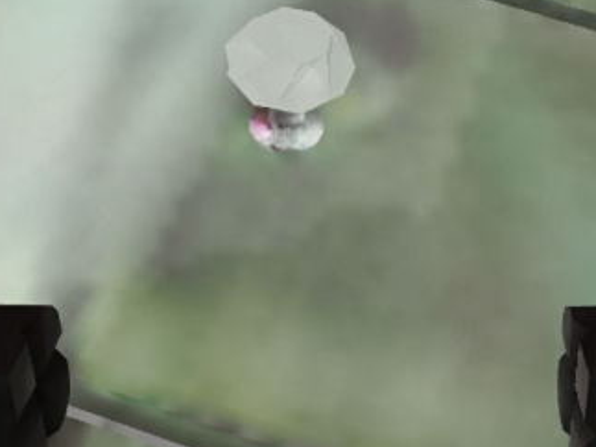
### Report the depth value at the surface at (x=386, y=351).
approx. 19.4 cm

### Depth reading at the surface at (x=266, y=183)?
approx. 21.7 cm

### The surface at (x=11, y=374) and the surface at (x=419, y=386): how much farther off is the second one?
approx. 7.0 cm

### For this image, determine the depth of the surface at (x=443, y=45).
approx. 24.6 cm

### Find the depth of the surface at (x=166, y=257).
approx. 20.5 cm

### What distance is the surface at (x=547, y=241) from the camera at?
approx. 21.1 cm

